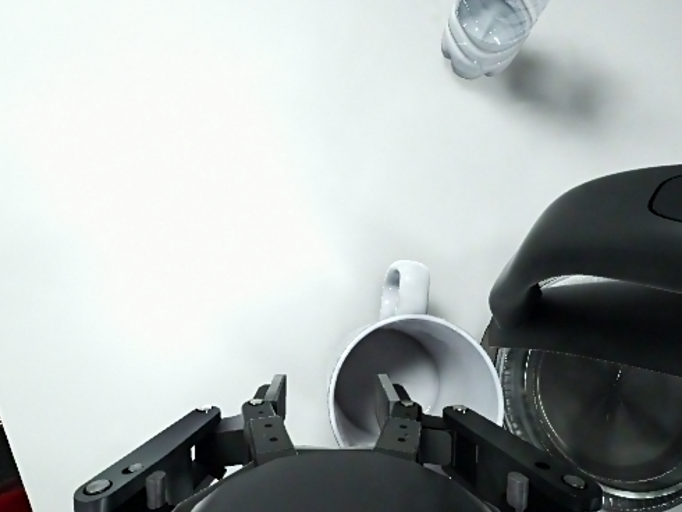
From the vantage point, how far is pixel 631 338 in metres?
0.151

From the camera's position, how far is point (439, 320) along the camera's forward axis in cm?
18.9

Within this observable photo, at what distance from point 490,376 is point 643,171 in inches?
4.42

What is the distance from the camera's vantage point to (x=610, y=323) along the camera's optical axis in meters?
0.162

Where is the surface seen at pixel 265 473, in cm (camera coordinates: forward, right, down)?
(5.8, -1.3, 3.7)

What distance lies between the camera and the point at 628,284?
0.562 feet

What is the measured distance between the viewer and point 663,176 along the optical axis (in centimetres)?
11.0

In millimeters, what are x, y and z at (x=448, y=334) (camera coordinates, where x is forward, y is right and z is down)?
(202, 59, 46)

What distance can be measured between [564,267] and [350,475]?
0.113 meters

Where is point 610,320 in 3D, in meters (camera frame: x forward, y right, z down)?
(0.162, 0.116, 0.030)

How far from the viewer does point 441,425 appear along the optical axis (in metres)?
0.138

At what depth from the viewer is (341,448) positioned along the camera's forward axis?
11.3cm

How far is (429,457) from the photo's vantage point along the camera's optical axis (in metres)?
0.135

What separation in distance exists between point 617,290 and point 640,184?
7.9 cm

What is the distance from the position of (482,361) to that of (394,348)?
95 mm

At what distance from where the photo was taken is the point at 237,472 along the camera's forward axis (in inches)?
3.81
